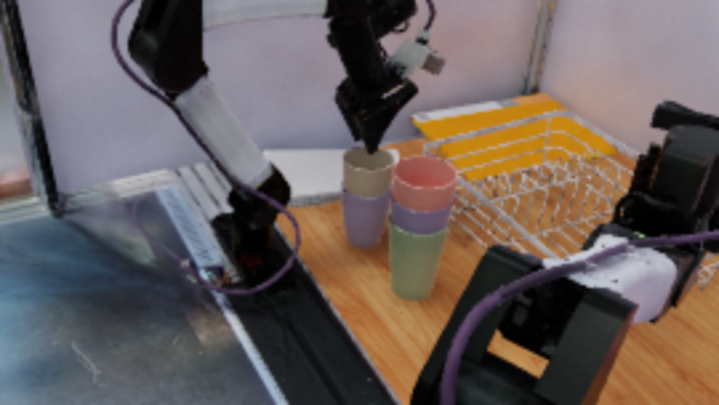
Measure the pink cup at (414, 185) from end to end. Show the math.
True size ≈ 8.2 cm
Endpoints: (392, 185), (455, 185)
Size in the image = 455 - 392 = 63 px
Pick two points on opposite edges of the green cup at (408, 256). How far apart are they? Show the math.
True size ≈ 7.1 cm
Endpoints: (389, 253), (439, 262)
Size in the image = sqrt((439 - 389)^2 + (262 - 253)^2) = 51 px
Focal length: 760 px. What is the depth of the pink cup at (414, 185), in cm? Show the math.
Distance from the camera = focal length * true size / size in the image = 760 * 8.2 / 63 = 98.9 cm
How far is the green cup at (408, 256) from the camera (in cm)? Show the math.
Distance from the camera = focal length * true size / size in the image = 760 * 7.1 / 51 = 105.8 cm
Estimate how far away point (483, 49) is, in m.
1.572
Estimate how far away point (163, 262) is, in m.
1.174
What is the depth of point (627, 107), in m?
1.451
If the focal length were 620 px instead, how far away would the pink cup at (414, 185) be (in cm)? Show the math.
Distance from the camera = focal length * true size / size in the image = 620 * 8.2 / 63 = 80.7 cm
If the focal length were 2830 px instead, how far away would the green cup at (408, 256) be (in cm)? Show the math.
Distance from the camera = focal length * true size / size in the image = 2830 * 7.1 / 51 = 394.0 cm
